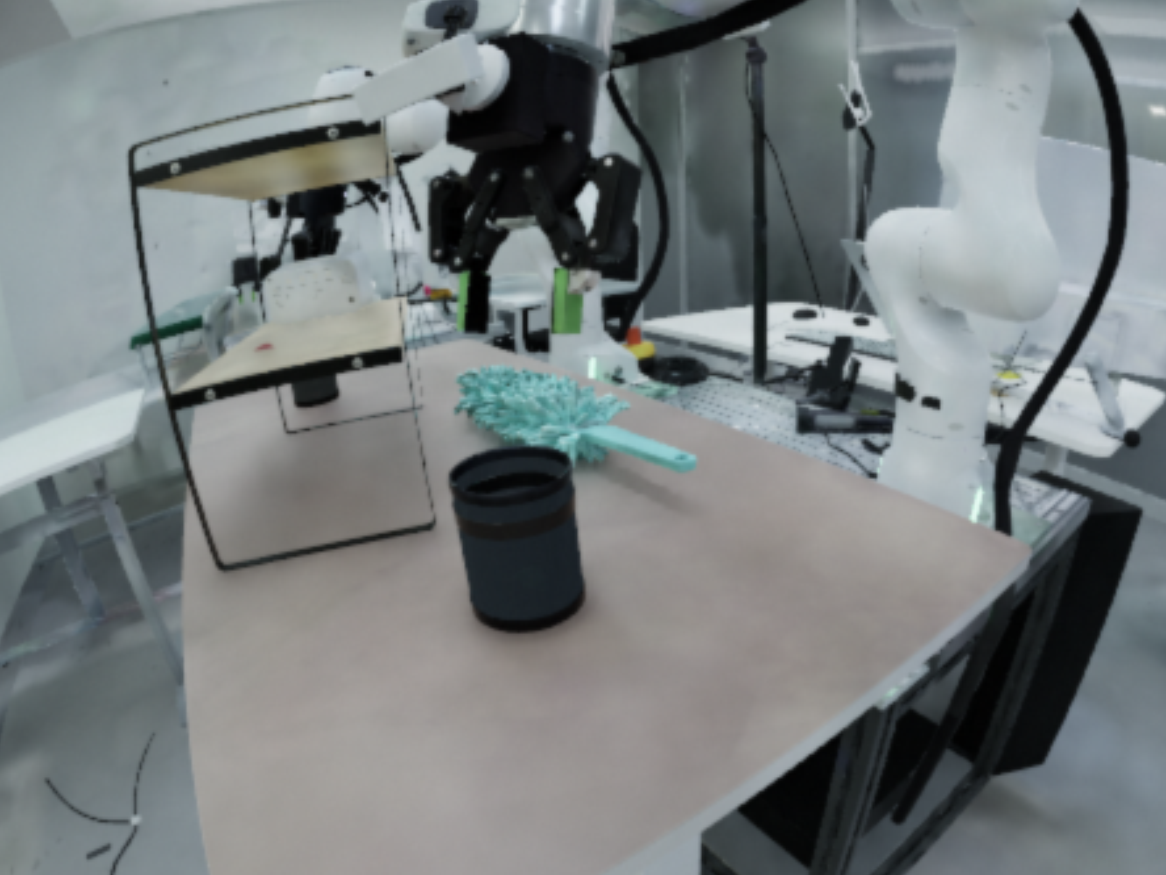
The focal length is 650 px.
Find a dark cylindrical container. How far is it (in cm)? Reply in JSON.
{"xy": [492, 487], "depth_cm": 43.1}
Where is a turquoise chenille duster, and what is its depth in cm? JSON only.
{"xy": [573, 432], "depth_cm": 62.9}
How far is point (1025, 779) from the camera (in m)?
1.244
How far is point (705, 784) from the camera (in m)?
0.295
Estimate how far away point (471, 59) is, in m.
0.232
